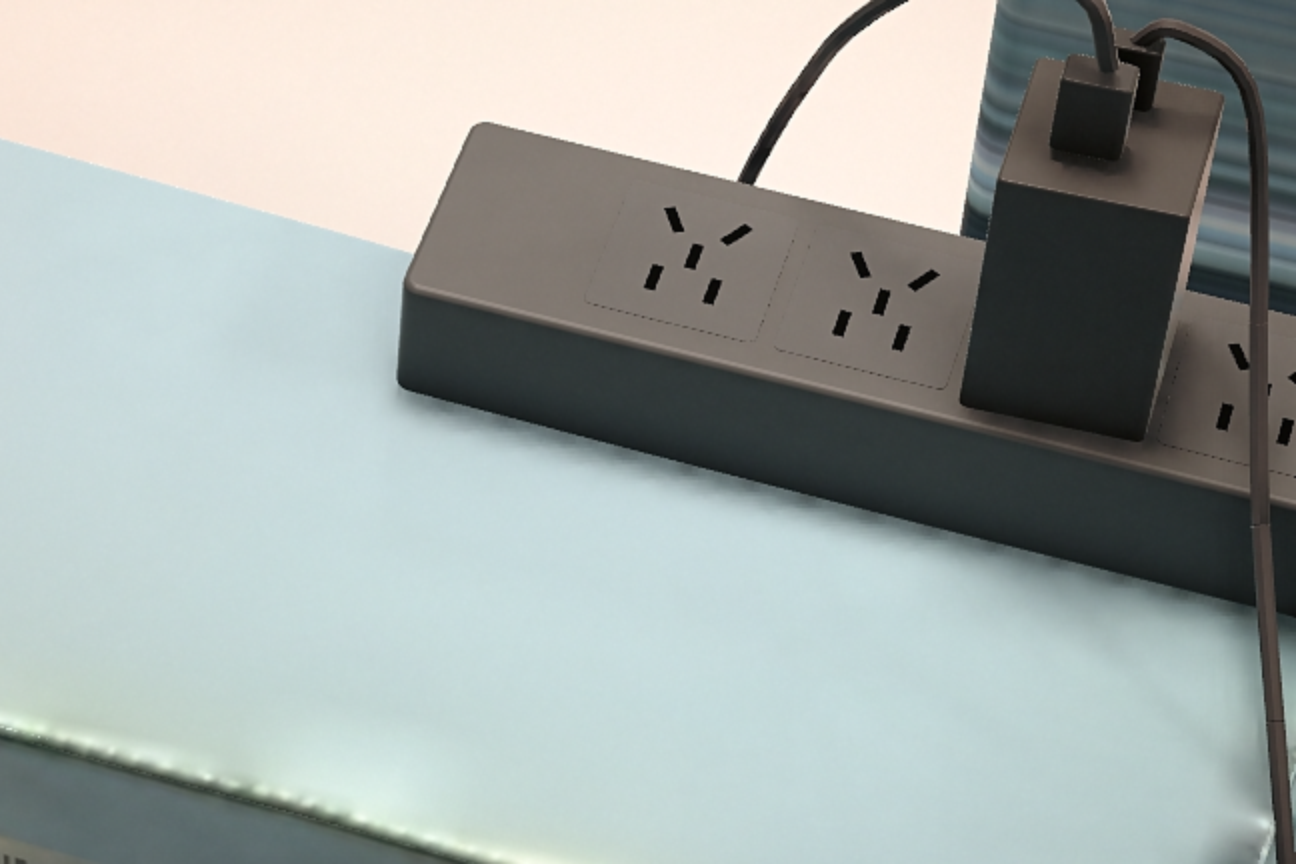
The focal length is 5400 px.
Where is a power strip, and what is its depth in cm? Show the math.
Location: (829, 327)
Endpoints: (816, 495), (885, 218)
Apparent size = √((885 - 816)² + (495 - 218)²) = 285 px
True size ≈ 6.3 cm
Depth = focal length × true size / apparent size = 5400 × 6.3 / 285 = 119.4 cm
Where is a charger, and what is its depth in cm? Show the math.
Location: (1097, 173)
Endpoints: (992, 207), (1193, 249)
Apparent size = √((1193 - 992)² + (249 - 207)²) = 205 px
True size ≈ 4.3 cm
Depth = focal length × true size / apparent size = 5400 × 4.3 / 205 = 113.3 cm
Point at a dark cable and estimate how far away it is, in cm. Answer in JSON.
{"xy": [1267, 637], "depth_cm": 108.4}
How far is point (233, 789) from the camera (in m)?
1.066
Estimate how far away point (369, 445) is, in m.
1.130
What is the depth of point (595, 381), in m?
1.123
